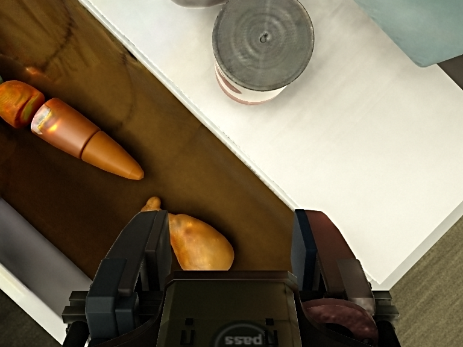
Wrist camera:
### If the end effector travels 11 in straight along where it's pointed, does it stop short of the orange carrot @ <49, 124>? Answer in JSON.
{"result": false}

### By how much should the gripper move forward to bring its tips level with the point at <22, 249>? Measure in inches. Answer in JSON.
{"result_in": 3.5}

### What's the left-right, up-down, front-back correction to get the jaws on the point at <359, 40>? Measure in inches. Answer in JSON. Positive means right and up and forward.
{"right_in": 2.8, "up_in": 2.1, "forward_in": 4.2}

